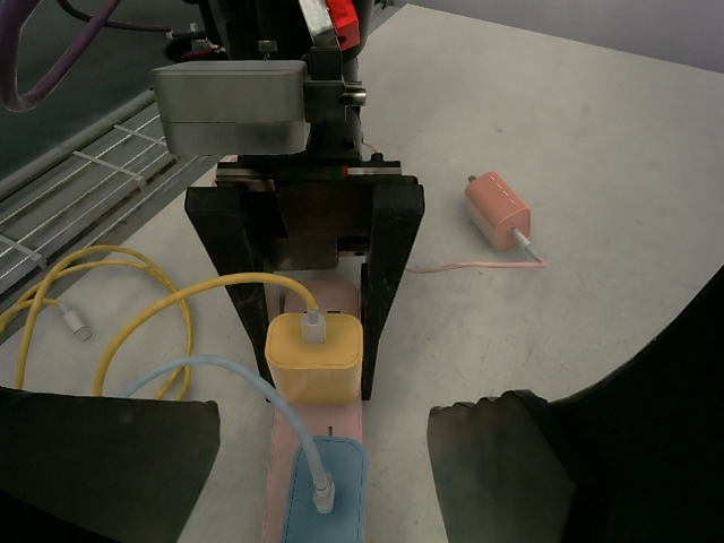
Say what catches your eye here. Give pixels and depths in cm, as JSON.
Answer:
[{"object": "blue charging cable", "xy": [179, 363], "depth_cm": 14.9}, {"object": "yellow charging cable", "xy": [76, 328], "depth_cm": 25.8}, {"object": "yellow plug", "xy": [292, 378], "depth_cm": 18.6}, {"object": "pink plug", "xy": [496, 196], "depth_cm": 29.2}, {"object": "pink charging cable", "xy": [540, 265], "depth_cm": 25.3}]

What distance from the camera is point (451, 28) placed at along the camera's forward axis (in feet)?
1.83

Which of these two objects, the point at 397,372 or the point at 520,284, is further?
the point at 520,284

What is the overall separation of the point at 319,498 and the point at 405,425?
10.9 cm

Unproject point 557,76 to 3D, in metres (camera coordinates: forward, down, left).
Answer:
(0.487, -0.228, -0.228)

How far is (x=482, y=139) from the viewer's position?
0.41 metres

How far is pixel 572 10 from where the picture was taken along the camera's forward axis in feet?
1.93

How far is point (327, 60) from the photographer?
4.97 inches

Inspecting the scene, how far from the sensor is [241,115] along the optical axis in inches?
4.65

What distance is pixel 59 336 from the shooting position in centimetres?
26.1

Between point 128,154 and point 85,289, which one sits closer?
point 85,289

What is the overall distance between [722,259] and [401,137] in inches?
10.98

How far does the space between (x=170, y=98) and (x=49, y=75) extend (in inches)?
6.47

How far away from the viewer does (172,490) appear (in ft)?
0.28

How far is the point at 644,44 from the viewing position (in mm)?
581

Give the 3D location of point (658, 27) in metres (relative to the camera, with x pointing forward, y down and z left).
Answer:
(0.562, -0.328, -0.400)

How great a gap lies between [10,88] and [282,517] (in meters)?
0.21
